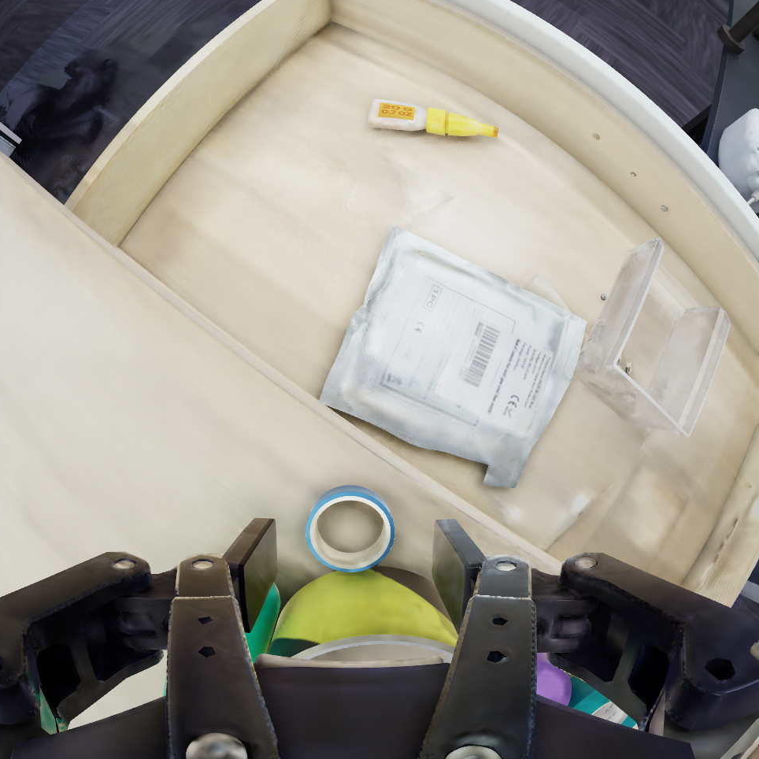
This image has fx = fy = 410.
The distance separating the clear plastic box at column 681, row 334 from the fingertips is 36.8 cm.
Ignoring sideways offset, the silver bag at column 489, row 360 is ahead of the fingertips along the gripper's axis by 17.4 cm.
Seen from the wrist camera, the silver bag at column 489, row 360 sits off the gripper axis vertically, at 6.9 cm up.
I need to move sideways to line up with the silver bag at column 489, row 360, and the move is 10.3 cm right.
As far as I can tell, the spot at column 639, row 135 is 25.1 cm from the camera.
Seen from the wrist camera, the spot at column 510, row 446 is offset from the fingertips by 12.3 cm right.
